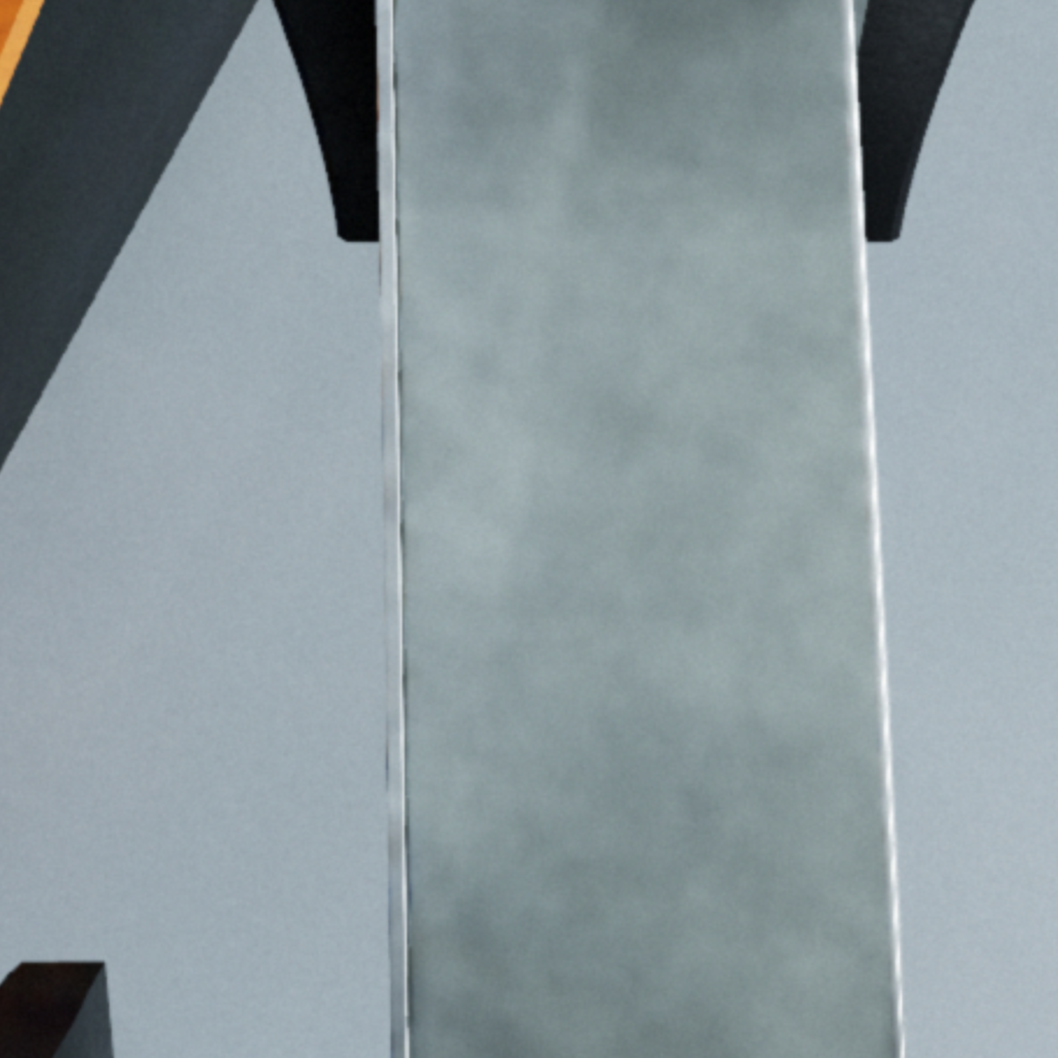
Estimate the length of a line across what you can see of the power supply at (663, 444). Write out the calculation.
Actual size ~ 3.9 cm
Edges: (381, 448), (876, 441)
Size in the image = sqrt((876 - 381)**2 + (448 - 441)**2) = 495 px
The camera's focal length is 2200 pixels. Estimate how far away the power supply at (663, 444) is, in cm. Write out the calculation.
Depth = focal length * actual size / size in the image = 2200 * 3.9 / 495 = 17.3 cm
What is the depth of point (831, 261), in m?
0.174
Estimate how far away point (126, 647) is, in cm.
81.1
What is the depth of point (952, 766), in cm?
79.3
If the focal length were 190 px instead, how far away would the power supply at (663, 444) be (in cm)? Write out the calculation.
Depth = focal length * actual size / size in the image = 190 * 3.9 / 495 = 1.5 cm
